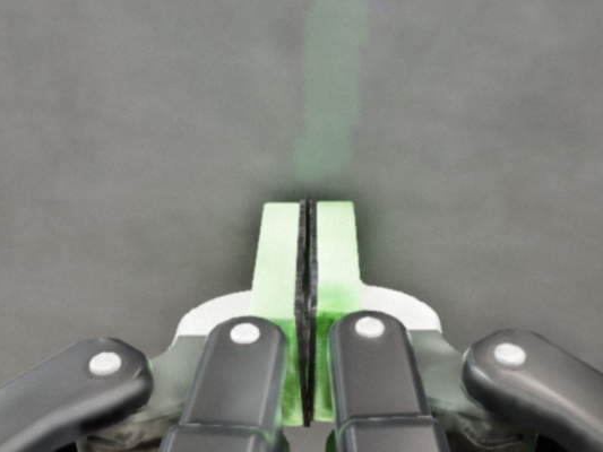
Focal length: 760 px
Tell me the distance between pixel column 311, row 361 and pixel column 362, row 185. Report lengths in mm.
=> 40
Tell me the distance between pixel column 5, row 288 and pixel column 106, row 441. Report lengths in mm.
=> 91
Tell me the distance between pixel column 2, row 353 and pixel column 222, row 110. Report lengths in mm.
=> 92
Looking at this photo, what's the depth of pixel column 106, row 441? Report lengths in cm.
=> 10.1
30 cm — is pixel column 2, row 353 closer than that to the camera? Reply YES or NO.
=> YES
